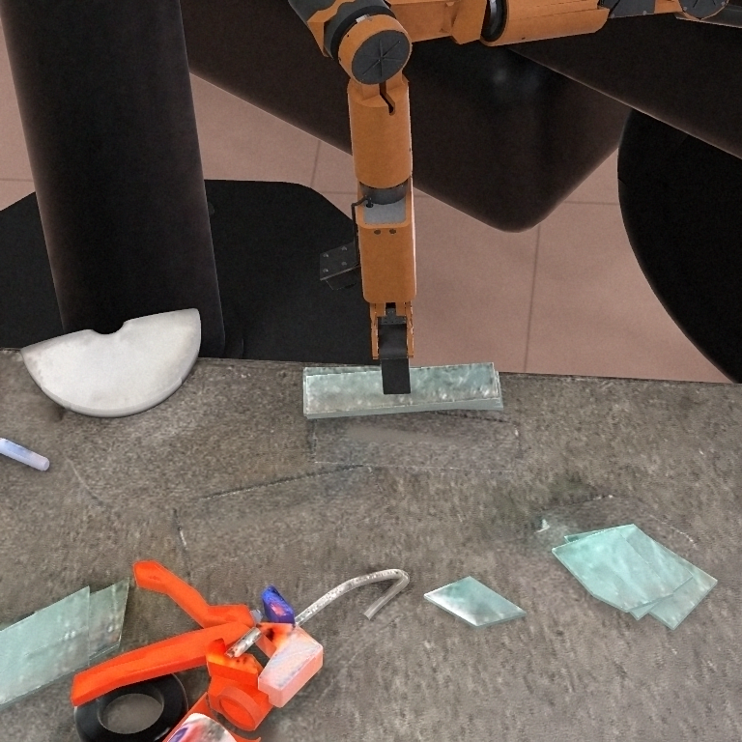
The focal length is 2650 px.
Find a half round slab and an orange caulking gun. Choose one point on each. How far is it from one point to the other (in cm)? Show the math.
Half round slab: at (131, 353), depth ≈ 217.6 cm
Orange caulking gun: at (291, 657), depth ≈ 192.8 cm
Offset across the image ≈ 26.2 cm
Depth offset = 217.6 - 192.8 = 24.8 cm
Distance = √(offset across the image² + depth offset²) = √(26.2² + 24.8²) = 36.1 cm
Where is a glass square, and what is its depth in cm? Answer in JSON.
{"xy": [474, 594], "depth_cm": 200.3}
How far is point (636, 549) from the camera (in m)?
2.018
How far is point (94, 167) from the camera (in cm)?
235.7
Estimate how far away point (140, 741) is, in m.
1.910
